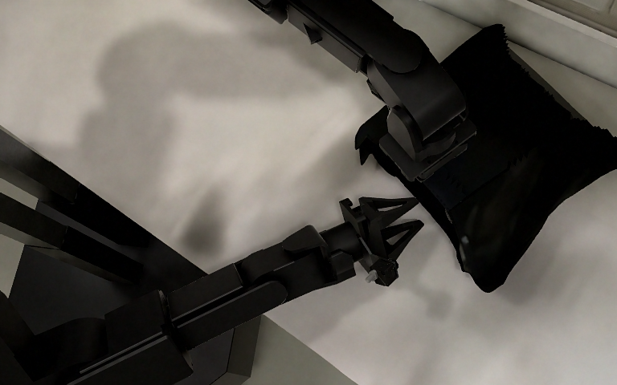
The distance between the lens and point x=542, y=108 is 848 millimetres.
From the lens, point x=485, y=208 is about 828 millimetres away.
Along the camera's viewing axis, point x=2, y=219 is 1051 millimetres out.
